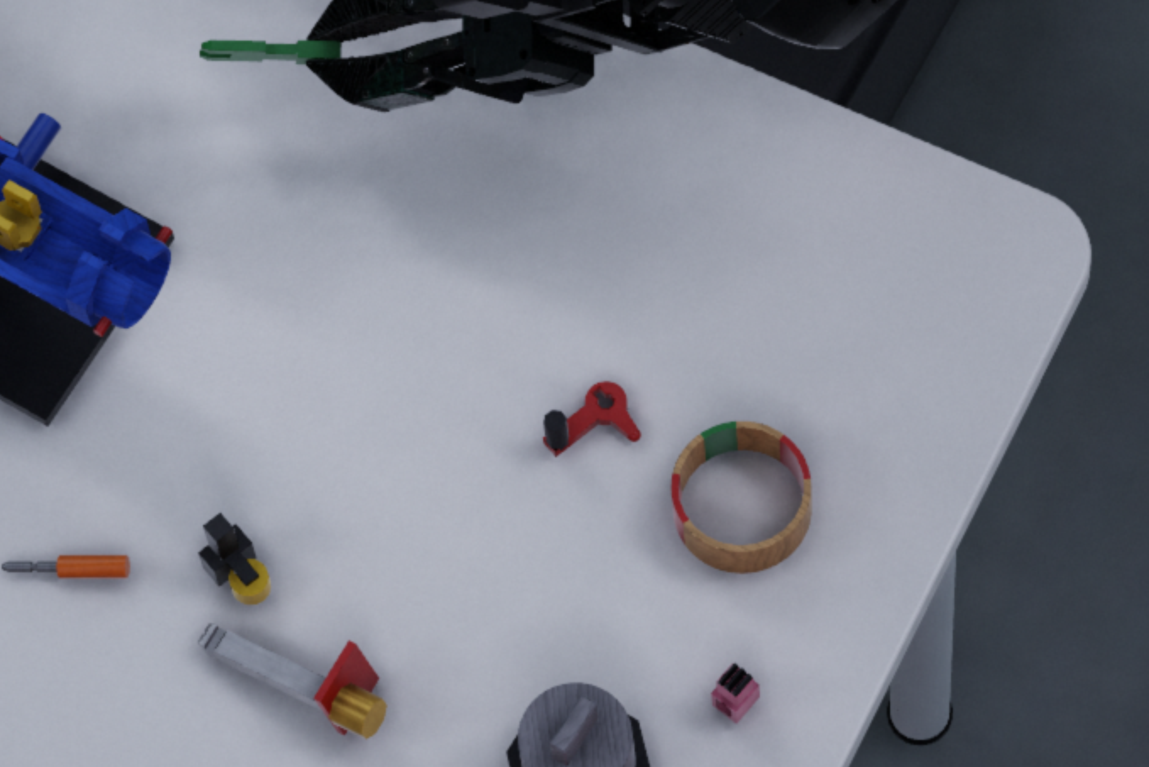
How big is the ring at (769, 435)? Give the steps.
Actual size ~ 8.2 cm
Edge pixels: (742, 422), (742, 573)
Size in pixels = 573 - 422 = 151 px
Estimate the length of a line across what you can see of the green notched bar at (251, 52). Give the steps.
Actual size ~ 7.8 cm
Edge pixels: (200, 52), (341, 52)
Size in pixels = 341 - 200 = 141 px
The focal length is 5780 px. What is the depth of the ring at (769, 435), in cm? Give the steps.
Depth = focal length * actual size / size in pixels = 5780 * 8.2 / 151 = 313.9 cm
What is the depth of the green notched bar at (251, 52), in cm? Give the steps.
Depth = focal length * actual size / size in pixels = 5780 * 7.8 / 141 = 319.7 cm
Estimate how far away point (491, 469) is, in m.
3.15
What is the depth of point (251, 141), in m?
3.24
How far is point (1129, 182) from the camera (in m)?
4.03
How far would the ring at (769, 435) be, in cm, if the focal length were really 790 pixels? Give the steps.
Depth = focal length * actual size / size in pixels = 790 * 8.2 / 151 = 42.9 cm
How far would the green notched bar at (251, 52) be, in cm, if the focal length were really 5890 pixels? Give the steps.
Depth = focal length * actual size / size in pixels = 5890 * 7.8 / 141 = 325.8 cm
